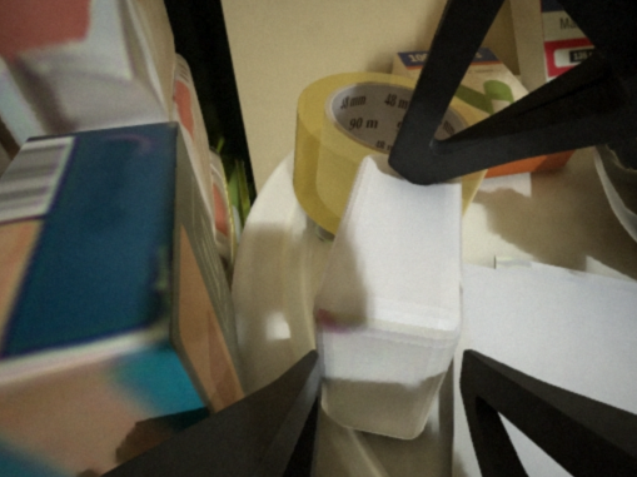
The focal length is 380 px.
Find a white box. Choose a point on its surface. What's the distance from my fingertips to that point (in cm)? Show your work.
Where the fingertips would meet: at (391, 367), depth ~ 12.1 cm
White box: at (397, 277), depth ~ 10.0 cm
Forward = object depth - fingertip depth = 10.0 - 12.1 = -2.1 cm
Right of the fingertips ~ -0.1 cm
Down from the fingertips ~ -2.9 cm
Straight-line distance = sqrt(forward**2 + right**2 + down**2) = sqrt((-2.1)**2 + (-0.1)**2 + (-2.9)**2) = 3.6 cm
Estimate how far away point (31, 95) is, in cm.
12.2
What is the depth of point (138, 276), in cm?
6.6
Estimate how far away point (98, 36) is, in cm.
11.6
